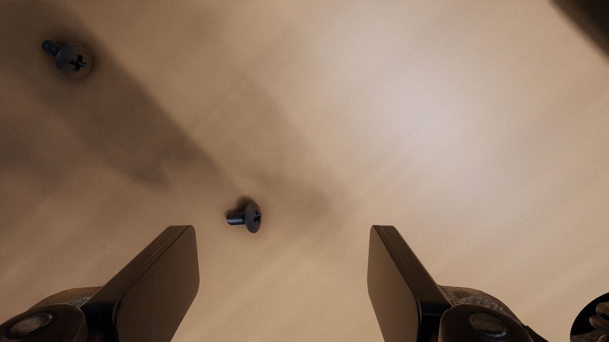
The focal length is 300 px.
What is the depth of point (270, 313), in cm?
16.6
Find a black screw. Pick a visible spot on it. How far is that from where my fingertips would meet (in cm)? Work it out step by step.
Where the fingertips would meet: at (283, 249), depth ~ 9.2 cm
Black screw: at (69, 62), depth ~ 12.6 cm
Ahead = object depth - fingertip depth = 12.6 - 9.2 = 3.4 cm
Right of the fingertips ~ -9.2 cm
Down from the fingertips ~ -7.0 cm
Straight-line distance = sqrt(ahead**2 + right**2 + down**2) = sqrt(3.4**2 + (-9.2)**2 + (-7.0)**2) = 12.0 cm
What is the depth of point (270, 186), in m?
0.15
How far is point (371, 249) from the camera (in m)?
0.09
